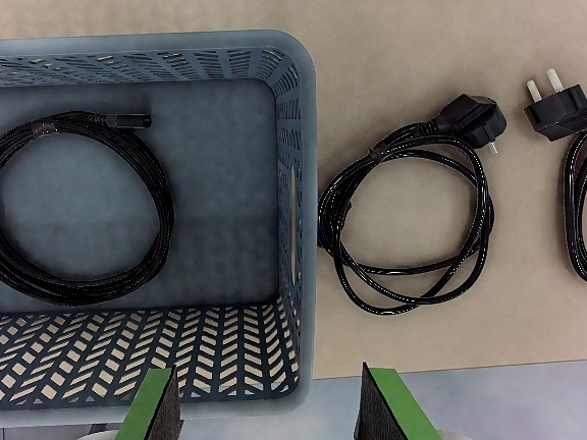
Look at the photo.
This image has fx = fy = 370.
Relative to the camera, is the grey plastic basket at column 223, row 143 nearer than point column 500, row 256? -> Yes.
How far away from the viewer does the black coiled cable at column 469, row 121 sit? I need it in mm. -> Approximately 298 mm.
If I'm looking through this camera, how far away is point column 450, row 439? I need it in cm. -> Approximately 9.2 cm.
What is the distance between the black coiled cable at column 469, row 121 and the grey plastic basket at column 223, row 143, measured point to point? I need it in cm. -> Approximately 19.2 cm.
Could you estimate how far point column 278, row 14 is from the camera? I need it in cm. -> Approximately 29.0 cm.
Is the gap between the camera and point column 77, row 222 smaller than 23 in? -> Yes.
